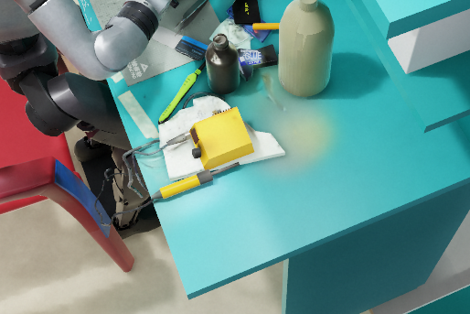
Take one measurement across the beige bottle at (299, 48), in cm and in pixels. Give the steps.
Actual size ~ 9.1 cm
Endpoints: (279, 48), (332, 48)
Size in pixels = 332 - 279 = 53 px
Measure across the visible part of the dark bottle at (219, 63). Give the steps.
Actual size ~ 5.7 cm
Endpoints: (205, 64), (238, 62)
Size in pixels = sqrt((238 - 205)**2 + (64 - 62)**2) = 33 px
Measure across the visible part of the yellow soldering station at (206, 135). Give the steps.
Actual size ~ 8.4 cm
Endpoints: (200, 120), (218, 165)
Size in pixels = sqrt((218 - 200)**2 + (165 - 120)**2) = 48 px
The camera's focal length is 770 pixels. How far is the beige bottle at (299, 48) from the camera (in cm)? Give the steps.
Distance from the camera = focal length * actual size / size in pixels = 770 * 9.1 / 53 = 132.2 cm
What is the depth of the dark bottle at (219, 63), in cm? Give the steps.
Distance from the camera = focal length * actual size / size in pixels = 770 * 5.7 / 33 = 133.0 cm
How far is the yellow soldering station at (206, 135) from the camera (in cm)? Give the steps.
Distance from the camera = focal length * actual size / size in pixels = 770 * 8.4 / 48 = 134.8 cm
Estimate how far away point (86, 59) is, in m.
1.121
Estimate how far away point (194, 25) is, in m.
1.471
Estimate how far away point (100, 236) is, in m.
1.740
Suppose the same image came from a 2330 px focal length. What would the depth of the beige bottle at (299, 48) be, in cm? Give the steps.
Distance from the camera = focal length * actual size / size in pixels = 2330 * 9.1 / 53 = 400.1 cm
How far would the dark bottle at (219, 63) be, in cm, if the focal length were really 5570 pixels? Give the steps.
Distance from the camera = focal length * actual size / size in pixels = 5570 * 5.7 / 33 = 962.1 cm
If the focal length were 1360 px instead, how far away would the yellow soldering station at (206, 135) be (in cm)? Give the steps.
Distance from the camera = focal length * actual size / size in pixels = 1360 * 8.4 / 48 = 238.0 cm
